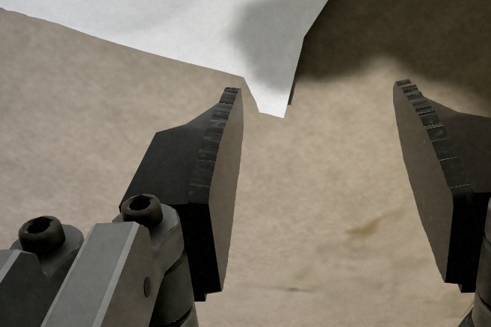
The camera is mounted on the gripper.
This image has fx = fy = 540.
Question: Fingertips to point (x=16, y=75): how far, in mm? Answer in a sentence.
Answer: The Euclidean distance from the gripper fingertips to point (x=16, y=75) is 112 millimetres.

Question: How far does the TCP still need to travel forward to reach the level of point (x=91, y=104), in mm? Answer in a sentence.
Answer: For the fingertips to be even with point (x=91, y=104), the arm must advance 51 millimetres.

Question: lateral delta fingertips to point (x=91, y=104)
I need it in mm. Answer in a sentence.
Answer: The left-right offset of point (x=91, y=104) with respect to the end effector is 79 millimetres to the left.

Question: If we only count the gripper's forward direction, how far is point (x=302, y=313) from the fingertips, in mm? Answer in a sentence.
Answer: Along the gripper's pointing direction, point (x=302, y=313) lies ahead of the fingertips by 95 millimetres.

Question: How far is point (x=302, y=313) displaced vertically from the end effector's aim, in the end effector frame, in mm? Answer in a sentence.
Answer: In the wrist camera image, the vertical offset of point (x=302, y=313) from the gripper's pointing line is 169 millimetres down.

